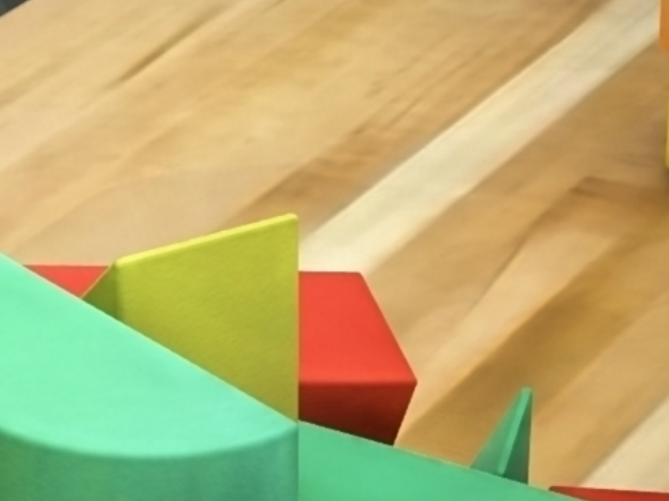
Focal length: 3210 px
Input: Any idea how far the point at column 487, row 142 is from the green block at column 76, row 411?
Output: Approximately 51.9 centimetres.
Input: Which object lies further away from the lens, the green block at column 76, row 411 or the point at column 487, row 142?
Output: The point at column 487, row 142.
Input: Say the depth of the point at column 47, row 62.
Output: Approximately 107.4 centimetres.
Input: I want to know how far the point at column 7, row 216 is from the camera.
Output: Approximately 97.5 centimetres.
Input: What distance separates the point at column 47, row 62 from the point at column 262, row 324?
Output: Approximately 51.1 centimetres.
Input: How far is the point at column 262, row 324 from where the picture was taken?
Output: Approximately 57.6 centimetres.
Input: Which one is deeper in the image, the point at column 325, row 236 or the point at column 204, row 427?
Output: The point at column 325, row 236.
